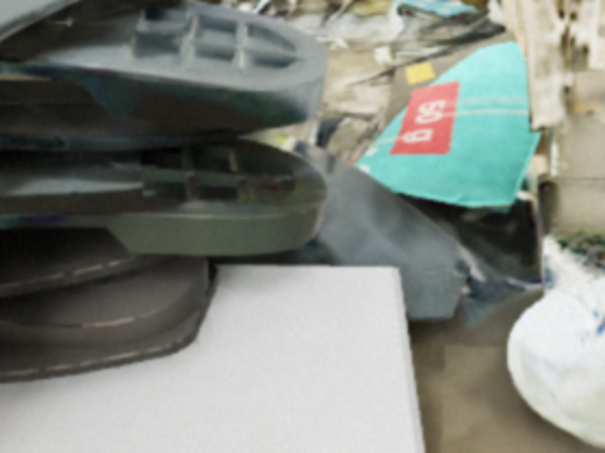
The distance from the camera to the surface at (172,308) is 14 inches.
The distance from the camera to the surface at (202,276) is 15 inches.
The distance from the camera to the surface at (324,252) is 17 inches.
The distance from the camera to the surface at (131,100) is 13 inches.
